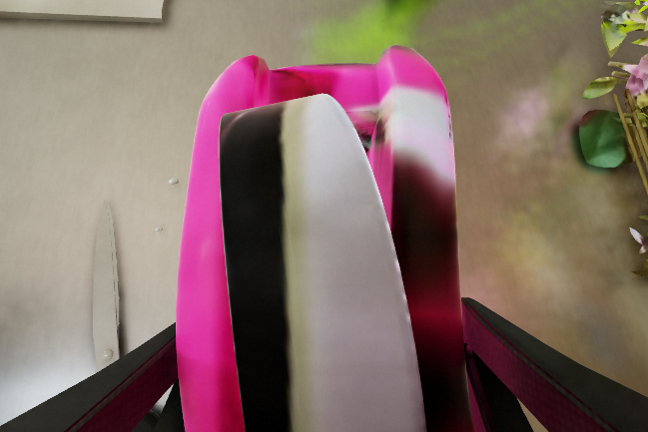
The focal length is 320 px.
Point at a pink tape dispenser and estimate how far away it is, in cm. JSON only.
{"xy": [278, 382], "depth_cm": 3.5}
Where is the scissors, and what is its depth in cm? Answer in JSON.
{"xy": [109, 347], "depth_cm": 20.5}
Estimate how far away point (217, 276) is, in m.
0.07
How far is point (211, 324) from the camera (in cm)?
6.7
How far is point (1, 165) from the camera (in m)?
0.25
